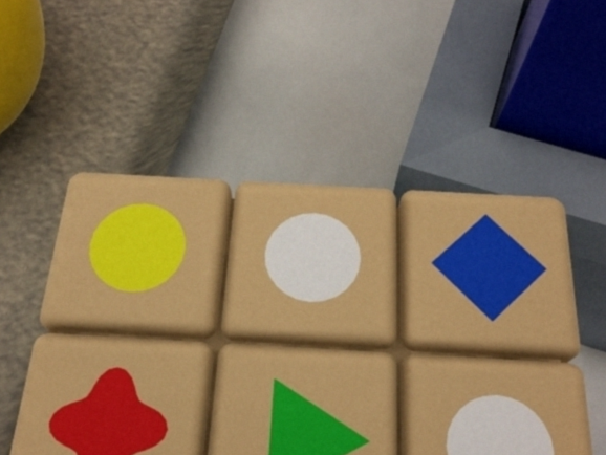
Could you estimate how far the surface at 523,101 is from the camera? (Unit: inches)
7.5 inches
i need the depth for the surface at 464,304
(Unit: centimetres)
7.6 centimetres
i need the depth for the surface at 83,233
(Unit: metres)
0.079 metres
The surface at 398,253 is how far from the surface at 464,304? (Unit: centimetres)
0.9 centimetres
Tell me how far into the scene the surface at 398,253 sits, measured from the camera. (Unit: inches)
3.2 inches
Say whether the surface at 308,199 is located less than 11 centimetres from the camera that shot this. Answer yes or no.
yes
